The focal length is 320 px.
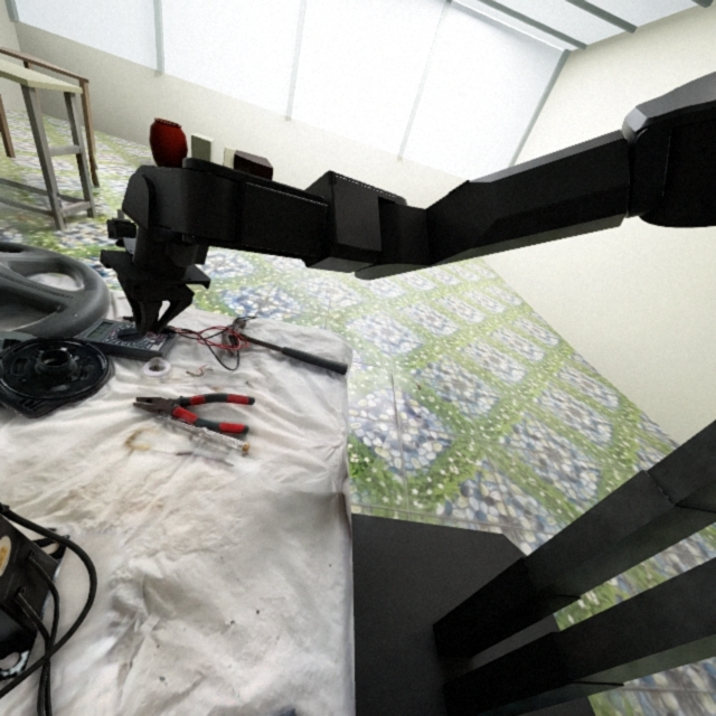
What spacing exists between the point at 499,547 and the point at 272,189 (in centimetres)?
104.0

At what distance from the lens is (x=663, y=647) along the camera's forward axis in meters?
0.319

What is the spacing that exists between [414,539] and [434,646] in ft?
0.707

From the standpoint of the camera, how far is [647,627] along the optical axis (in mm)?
336

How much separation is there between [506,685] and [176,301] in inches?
29.17

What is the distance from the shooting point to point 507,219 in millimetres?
363

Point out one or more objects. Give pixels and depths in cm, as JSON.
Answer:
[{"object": "black power cord", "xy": [31, 669], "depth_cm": 23.8}, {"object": "black round motor cover", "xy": [39, 380], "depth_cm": 44.0}, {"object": "black handled hammer", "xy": [320, 360], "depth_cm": 65.5}]

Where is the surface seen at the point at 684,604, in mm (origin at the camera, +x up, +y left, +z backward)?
(-243, -321, -312)

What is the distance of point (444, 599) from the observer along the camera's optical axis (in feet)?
2.475

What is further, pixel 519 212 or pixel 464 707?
pixel 464 707

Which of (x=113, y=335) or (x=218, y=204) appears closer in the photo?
(x=218, y=204)

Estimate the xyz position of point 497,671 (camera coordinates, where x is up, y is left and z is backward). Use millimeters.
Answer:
(-503, -223, -508)

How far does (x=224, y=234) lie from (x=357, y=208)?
0.170 metres

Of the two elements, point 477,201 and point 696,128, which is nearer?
point 696,128

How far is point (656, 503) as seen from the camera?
35.3 cm

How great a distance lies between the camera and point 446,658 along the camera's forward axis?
665 mm

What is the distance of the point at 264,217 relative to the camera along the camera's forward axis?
0.343 m

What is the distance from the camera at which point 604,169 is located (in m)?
0.312
